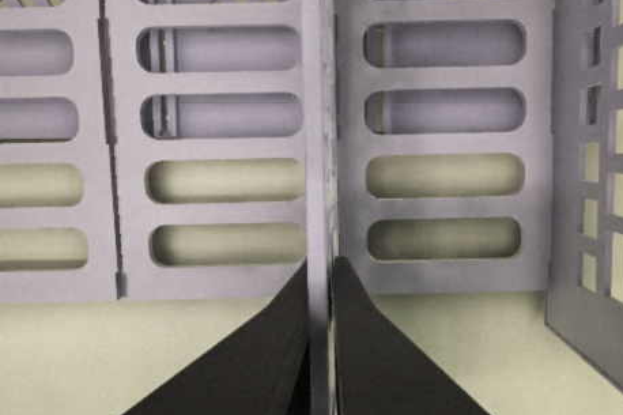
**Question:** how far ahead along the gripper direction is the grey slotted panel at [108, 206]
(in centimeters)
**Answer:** Moving straight along its axis, the tool tip reaches the level of the grey slotted panel at [108, 206] after 4.9 centimeters.

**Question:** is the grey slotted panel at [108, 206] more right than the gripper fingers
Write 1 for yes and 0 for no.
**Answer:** 0

